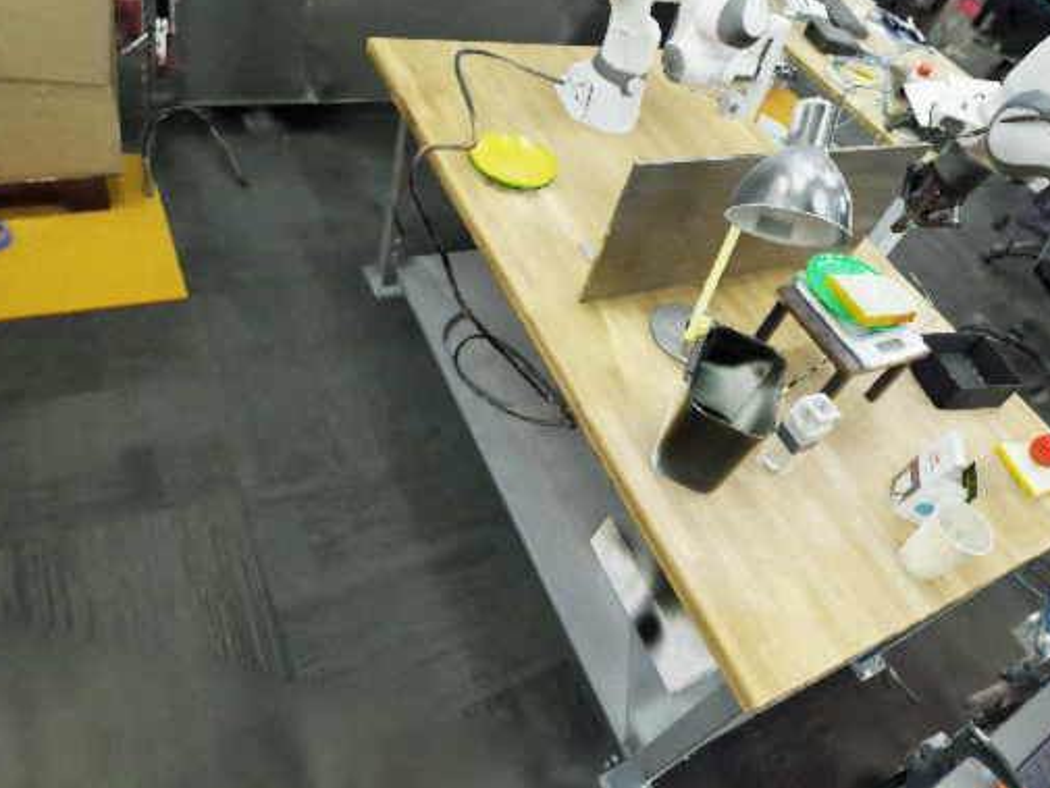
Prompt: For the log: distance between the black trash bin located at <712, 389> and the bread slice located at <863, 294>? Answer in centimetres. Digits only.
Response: 29

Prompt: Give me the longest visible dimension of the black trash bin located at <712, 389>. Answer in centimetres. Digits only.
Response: 24

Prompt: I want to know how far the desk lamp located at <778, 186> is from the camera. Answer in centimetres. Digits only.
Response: 88

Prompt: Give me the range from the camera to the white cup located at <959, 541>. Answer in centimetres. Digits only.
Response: 113

